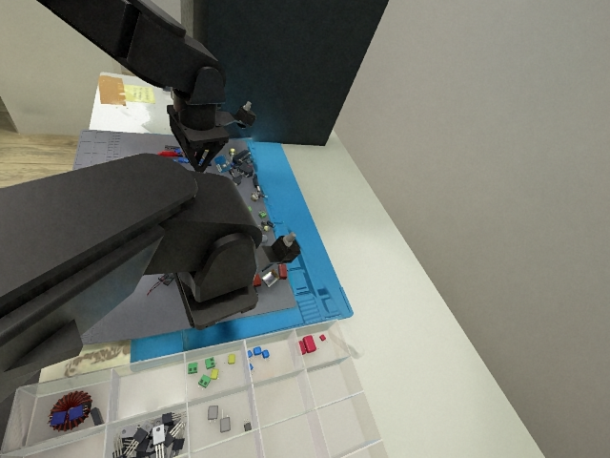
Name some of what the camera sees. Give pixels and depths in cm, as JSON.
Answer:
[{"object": "wound choke", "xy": [65, 401], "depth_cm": 26.9}]

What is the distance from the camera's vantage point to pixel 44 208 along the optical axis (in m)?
0.112

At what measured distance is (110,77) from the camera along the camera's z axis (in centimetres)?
65.8

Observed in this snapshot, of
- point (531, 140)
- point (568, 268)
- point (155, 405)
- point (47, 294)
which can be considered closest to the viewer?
point (47, 294)

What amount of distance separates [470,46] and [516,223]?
0.861 m

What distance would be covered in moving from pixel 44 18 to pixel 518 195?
2187mm

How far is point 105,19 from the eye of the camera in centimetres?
32.2

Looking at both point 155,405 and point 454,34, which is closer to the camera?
point 155,405

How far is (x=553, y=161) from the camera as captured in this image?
3.492 feet

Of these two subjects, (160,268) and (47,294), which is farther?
(160,268)

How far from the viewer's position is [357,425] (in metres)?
0.345

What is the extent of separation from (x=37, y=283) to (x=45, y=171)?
1.826 m

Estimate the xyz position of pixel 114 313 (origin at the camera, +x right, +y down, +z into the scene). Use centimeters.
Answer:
(-23.6, 10.5, 34.1)

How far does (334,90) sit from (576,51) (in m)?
1.020

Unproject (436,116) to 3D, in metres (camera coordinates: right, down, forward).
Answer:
(0.715, -0.611, 1.500)

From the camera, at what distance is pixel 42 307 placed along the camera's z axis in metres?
0.097

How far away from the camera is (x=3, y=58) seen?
1248mm

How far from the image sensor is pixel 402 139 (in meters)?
1.722
